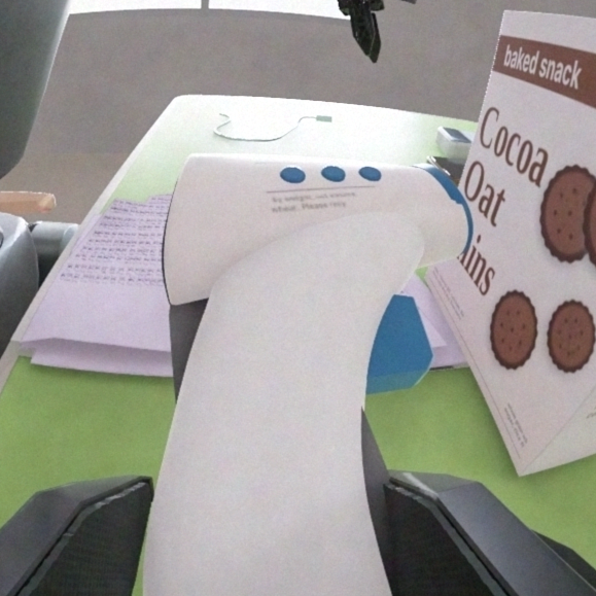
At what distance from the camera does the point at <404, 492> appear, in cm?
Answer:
5 centimeters
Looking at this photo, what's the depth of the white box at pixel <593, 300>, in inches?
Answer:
5 inches
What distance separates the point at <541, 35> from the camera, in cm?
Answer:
13 centimeters
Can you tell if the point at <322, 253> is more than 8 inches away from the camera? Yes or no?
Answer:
No
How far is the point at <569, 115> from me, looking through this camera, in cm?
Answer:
12 centimeters
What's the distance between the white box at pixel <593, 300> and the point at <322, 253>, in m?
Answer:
0.11 meters
